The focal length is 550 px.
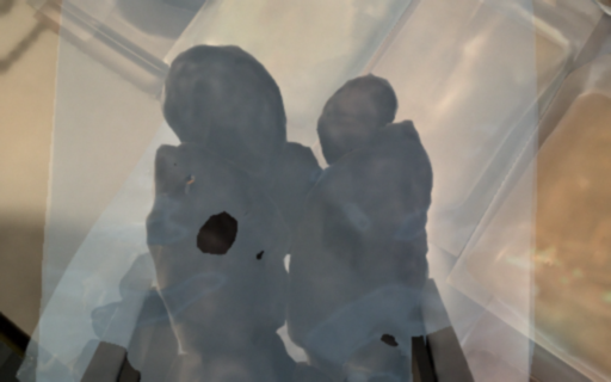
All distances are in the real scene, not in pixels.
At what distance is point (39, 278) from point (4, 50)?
12.6 cm

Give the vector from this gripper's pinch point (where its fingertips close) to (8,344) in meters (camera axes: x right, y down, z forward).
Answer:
(-0.138, 0.046, 0.152)

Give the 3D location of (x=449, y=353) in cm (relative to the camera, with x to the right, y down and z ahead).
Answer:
(2.3, 2.6, 8.8)

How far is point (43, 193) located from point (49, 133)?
1.27 inches

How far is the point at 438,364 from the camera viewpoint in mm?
86

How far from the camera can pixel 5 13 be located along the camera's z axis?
0.299 m

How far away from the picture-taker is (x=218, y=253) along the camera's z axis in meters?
0.089

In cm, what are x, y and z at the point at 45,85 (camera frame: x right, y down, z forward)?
(-13.7, -5.6, 28.9)

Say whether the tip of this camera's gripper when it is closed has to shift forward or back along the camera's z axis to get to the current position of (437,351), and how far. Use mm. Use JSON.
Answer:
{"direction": "back", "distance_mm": 21}

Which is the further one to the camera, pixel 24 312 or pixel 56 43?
pixel 56 43

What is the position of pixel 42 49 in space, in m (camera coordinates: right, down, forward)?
(-0.142, -0.076, 0.293)

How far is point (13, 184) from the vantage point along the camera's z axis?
27.6cm

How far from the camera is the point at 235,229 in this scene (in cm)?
9.0

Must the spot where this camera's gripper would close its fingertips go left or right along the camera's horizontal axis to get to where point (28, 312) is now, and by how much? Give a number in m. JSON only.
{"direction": "left", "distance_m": 0.129}

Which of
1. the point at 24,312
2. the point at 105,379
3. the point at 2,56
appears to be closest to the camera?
the point at 105,379

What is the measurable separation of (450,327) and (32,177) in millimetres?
248

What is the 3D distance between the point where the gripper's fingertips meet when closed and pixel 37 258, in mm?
203

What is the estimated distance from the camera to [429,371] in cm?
8.5

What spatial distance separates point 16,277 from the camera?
266mm

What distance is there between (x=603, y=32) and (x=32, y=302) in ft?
1.062

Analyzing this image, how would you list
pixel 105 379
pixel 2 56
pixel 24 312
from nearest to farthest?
pixel 105 379 < pixel 24 312 < pixel 2 56

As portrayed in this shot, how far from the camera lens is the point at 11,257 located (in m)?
0.268

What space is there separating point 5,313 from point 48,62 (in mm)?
131

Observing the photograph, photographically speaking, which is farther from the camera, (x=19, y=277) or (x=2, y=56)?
(x=2, y=56)

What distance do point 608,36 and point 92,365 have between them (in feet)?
1.000

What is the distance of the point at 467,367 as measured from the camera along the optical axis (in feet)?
0.281
